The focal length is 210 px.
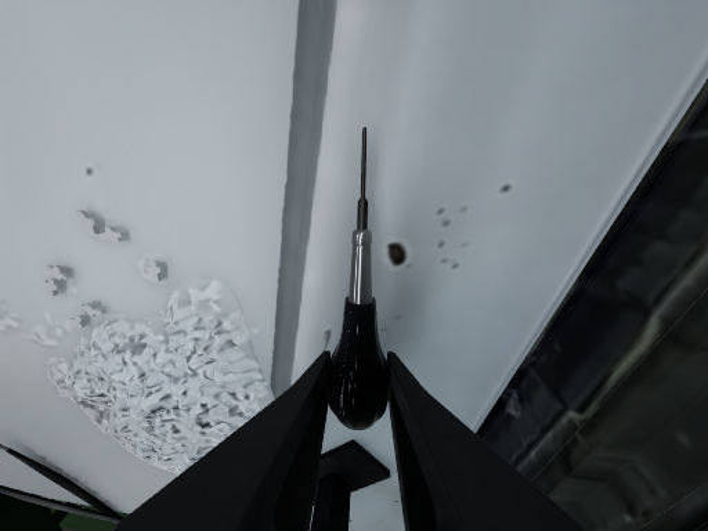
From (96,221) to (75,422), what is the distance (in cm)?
13.2

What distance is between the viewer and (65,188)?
0.073 m

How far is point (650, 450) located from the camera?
0.080 meters

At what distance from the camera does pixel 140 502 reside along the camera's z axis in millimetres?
147

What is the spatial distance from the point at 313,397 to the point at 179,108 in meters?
0.098

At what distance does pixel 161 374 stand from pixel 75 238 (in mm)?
62

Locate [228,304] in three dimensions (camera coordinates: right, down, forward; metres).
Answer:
(-0.049, 0.016, 0.083)

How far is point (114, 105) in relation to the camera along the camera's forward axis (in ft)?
0.207

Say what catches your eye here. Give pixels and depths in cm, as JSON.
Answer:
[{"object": "black tweezers", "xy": [96, 504], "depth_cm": 14.7}, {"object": "black screwdriver", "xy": [365, 362], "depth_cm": 8.0}]

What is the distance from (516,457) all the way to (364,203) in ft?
0.533

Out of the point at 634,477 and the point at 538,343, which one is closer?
the point at 634,477

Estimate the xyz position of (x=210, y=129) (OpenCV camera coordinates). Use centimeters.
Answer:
(-4.3, -4.1, 6.4)

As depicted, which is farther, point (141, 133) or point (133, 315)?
point (133, 315)

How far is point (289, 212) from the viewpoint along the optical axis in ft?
0.254

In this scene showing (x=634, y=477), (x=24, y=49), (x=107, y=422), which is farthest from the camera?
(x=107, y=422)

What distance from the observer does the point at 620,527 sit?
0.273 ft

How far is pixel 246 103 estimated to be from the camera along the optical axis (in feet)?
0.199

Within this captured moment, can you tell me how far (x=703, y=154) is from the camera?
0.076 m
